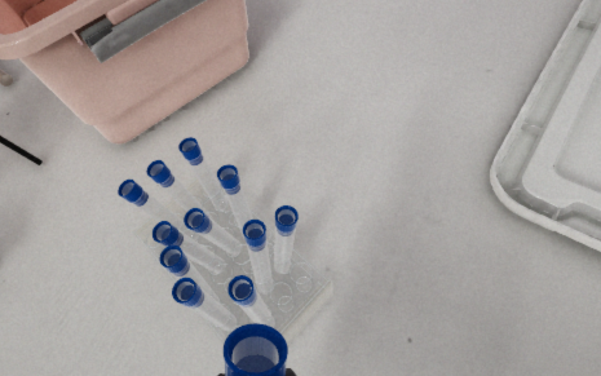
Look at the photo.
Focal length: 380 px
Let me know whether the spot at (401, 69) is farther from the camera than 0.77m. Write 1 for yes and 0 for no.
0
Let me know whether the blue capped test tube located at (164, 213) is farther from the camera than 0.6m. Write 1 for yes and 0 for no.
0
Let me know whether the spot at (206, 102) is farther from the camera than 0.2m. Write 1 for yes and 0 for no.
1
Let me know whether the spot at (114, 123) is farther from the camera than 0.5m. Write 1 for yes and 0 for no.
0
Let me know whether the spot at (544, 283) is farther from the camera than 0.5m. Write 1 for yes and 0 for no.
0
Let me know whether the spot at (549, 128) is farther from the camera than 0.7m. Write 1 for yes and 0 for no.
0
How far does the camera sit from the spot at (136, 366)? No need to be exact.
0.25m
How far back from the lens is the spot at (219, 57)? No need to be exact.
0.35m
